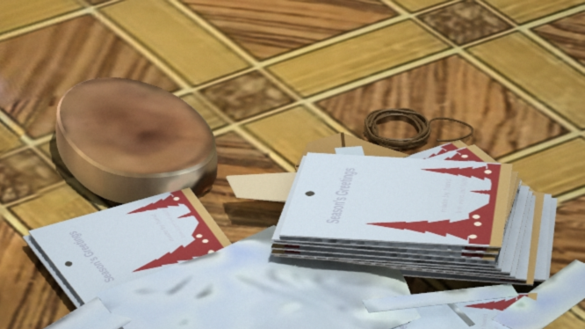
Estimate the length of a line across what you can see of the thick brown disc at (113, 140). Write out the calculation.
Real size ≈ 7.2 cm
Opposite edges: (57, 147), (211, 129)
Size in pixels = √((211 − 57)² + (147 − 129)²) = 155 px
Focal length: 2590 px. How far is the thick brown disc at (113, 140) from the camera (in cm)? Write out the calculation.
Distance from the camera = focal length × real size / size in pixels = 2590 × 7.2 / 155 = 120.3 cm
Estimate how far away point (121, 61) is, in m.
1.278
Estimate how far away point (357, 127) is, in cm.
123.3
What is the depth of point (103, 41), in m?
1.292
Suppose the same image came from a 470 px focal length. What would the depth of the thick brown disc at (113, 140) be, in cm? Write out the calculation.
Distance from the camera = focal length × real size / size in pixels = 470 × 7.2 / 155 = 21.8 cm
